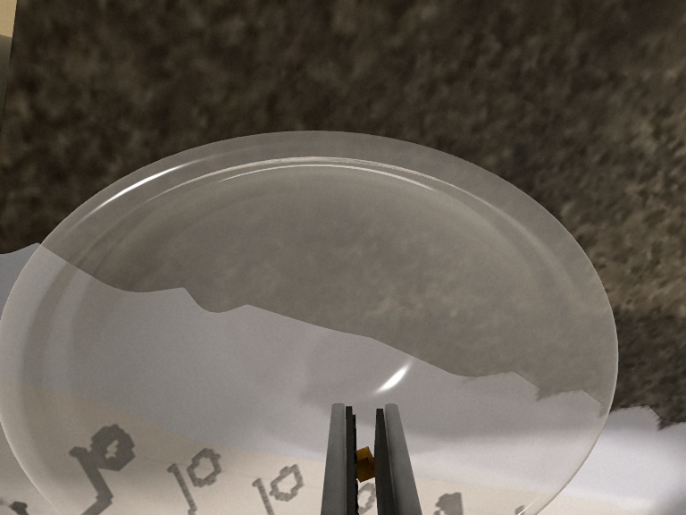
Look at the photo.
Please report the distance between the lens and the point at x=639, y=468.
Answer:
I'd say 194 mm.
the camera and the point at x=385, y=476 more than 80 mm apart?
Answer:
yes
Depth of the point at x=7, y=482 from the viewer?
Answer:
That's 168 mm.
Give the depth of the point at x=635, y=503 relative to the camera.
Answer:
Approximately 203 mm.
